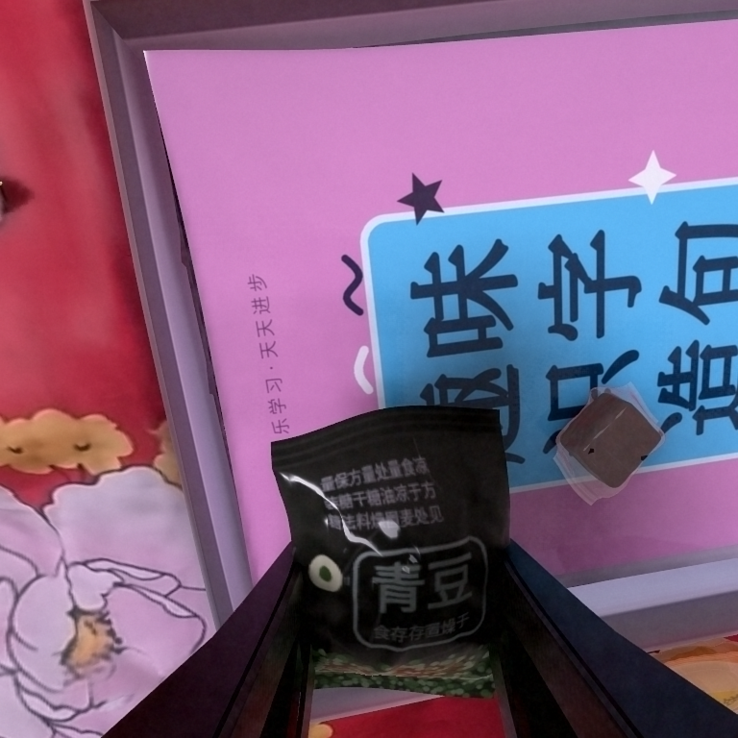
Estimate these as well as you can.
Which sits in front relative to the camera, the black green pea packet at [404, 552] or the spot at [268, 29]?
The black green pea packet at [404, 552].

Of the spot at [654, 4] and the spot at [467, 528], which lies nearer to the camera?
The spot at [467, 528].

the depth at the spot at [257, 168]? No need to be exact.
6in.

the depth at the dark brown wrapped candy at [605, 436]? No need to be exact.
6in.

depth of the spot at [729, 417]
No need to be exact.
7in.

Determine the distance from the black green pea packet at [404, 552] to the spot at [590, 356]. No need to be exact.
5in.

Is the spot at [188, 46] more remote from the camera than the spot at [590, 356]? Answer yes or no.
No.

